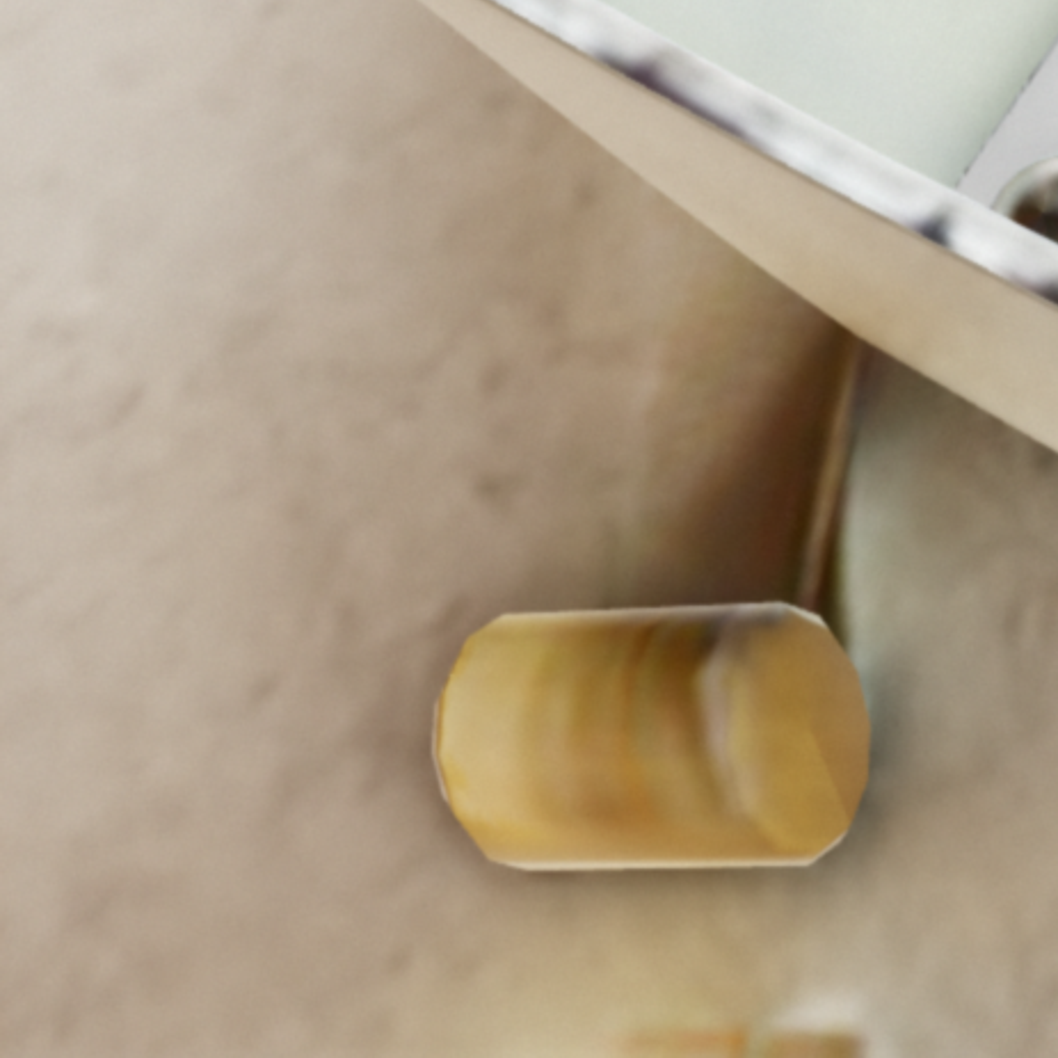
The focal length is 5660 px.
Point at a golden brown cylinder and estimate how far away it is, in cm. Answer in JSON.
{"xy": [524, 773], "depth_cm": 56.3}
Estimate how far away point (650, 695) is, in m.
0.56
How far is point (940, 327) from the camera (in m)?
0.51
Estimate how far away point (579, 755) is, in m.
0.56
